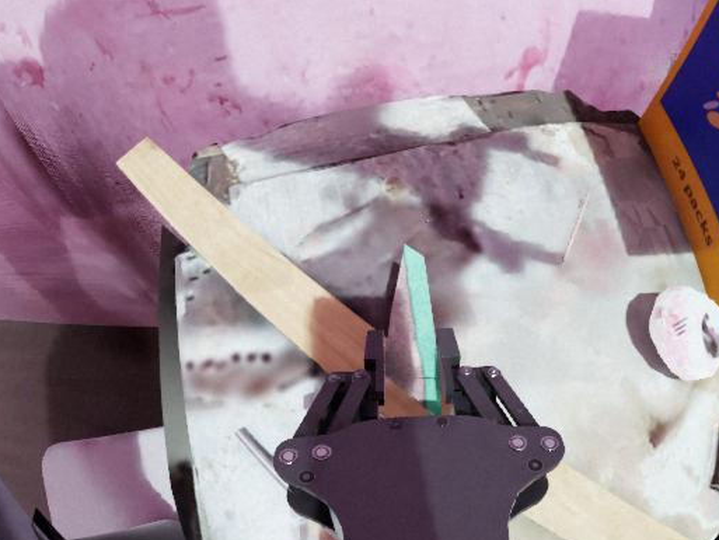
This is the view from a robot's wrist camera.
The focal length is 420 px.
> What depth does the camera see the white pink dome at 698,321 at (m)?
0.199 metres, roughly.
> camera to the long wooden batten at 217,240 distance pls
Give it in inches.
Looks like 10.7 inches.
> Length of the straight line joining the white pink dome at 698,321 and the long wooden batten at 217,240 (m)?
The distance is about 0.320 metres.
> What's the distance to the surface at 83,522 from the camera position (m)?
0.585 metres from the camera.
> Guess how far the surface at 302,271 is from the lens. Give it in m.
Estimated at 0.261 metres.
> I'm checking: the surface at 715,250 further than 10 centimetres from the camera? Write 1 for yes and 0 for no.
1
